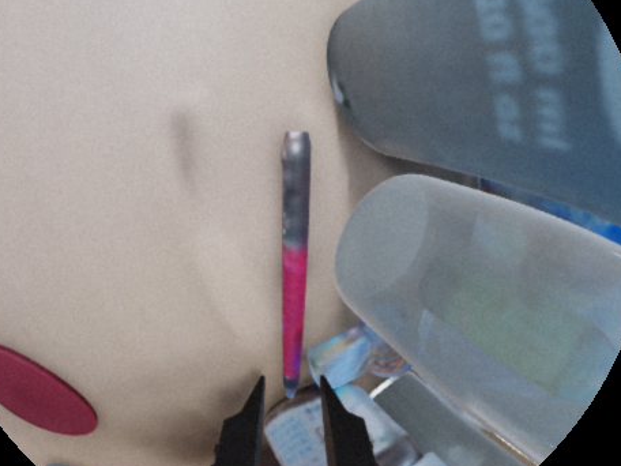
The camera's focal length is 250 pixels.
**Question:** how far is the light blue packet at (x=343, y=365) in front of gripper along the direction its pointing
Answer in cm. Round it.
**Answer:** 2 centimeters along the approach axis.

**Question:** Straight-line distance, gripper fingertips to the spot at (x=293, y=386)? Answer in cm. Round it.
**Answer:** About 3 centimeters straight-line.

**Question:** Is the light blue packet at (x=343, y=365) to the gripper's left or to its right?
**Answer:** Right, that's it.

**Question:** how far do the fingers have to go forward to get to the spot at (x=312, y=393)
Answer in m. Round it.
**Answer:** The spot at (x=312, y=393) is 0.02 meters ahead.

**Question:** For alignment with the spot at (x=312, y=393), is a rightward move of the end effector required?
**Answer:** Yes.

